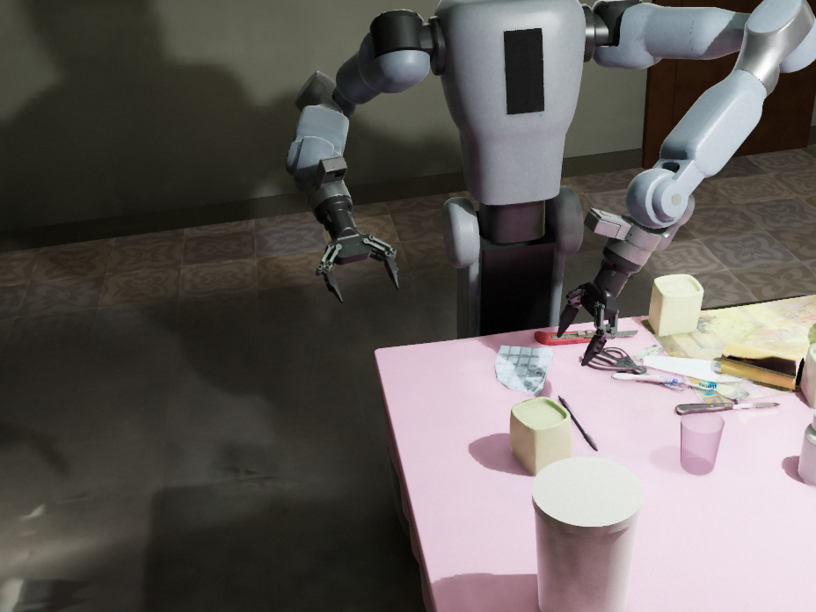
> Set the gripper width for the pale container at (682, 309): how wide is it?
(a) 1.4 feet (b) 0.3 feet (c) 0.5 feet (d) 0.8 feet
b
> I want to know how far the pale green container at (538, 439) is from the camera.
(a) 11.8 feet (b) 7.7 feet (c) 5.0 feet
c
